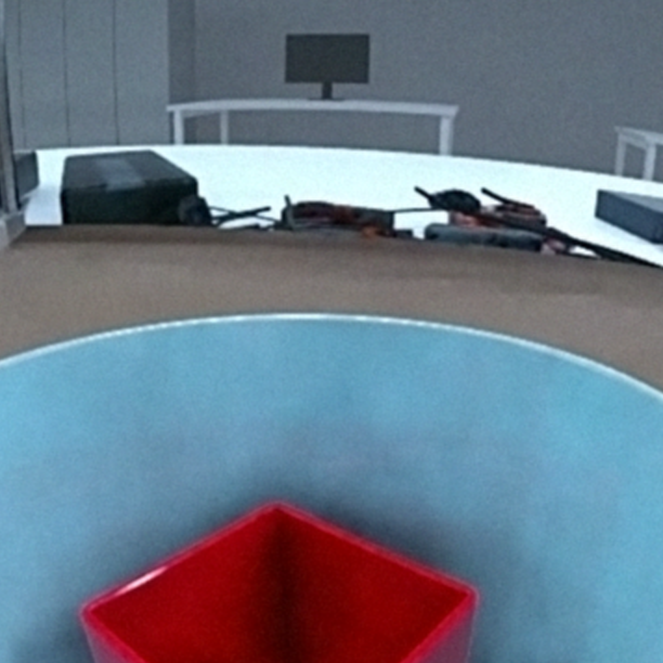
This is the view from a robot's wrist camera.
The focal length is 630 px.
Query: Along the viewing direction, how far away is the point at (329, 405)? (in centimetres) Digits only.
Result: 8.3
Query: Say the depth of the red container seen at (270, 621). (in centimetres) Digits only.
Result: 8.0
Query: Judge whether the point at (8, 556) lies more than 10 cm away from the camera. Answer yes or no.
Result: No
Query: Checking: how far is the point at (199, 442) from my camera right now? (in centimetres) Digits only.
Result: 8.2
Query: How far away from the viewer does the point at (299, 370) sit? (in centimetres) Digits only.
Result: 8.2
